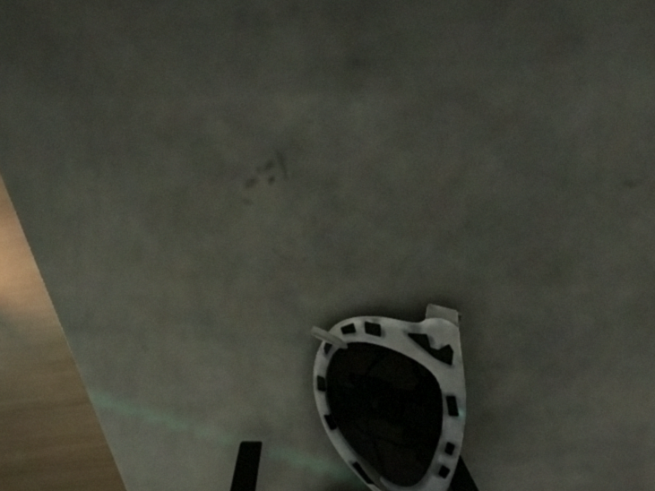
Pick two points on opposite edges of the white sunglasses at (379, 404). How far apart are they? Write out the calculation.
Real size ≈ 4.5 cm
Edges: (316, 404), (465, 404)
Size in pixels = 465 - 316 = 149 px
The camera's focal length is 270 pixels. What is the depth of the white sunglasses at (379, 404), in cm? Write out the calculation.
Distance = focal length * real size / size in pixels = 270 * 4.5 / 149 = 8.2 cm
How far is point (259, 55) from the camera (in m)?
0.077
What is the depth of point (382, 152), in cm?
8.2
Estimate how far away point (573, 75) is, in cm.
7.6
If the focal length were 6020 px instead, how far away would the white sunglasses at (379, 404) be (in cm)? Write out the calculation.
Distance = focal length * real size / size in pixels = 6020 * 4.5 / 149 = 181.8 cm
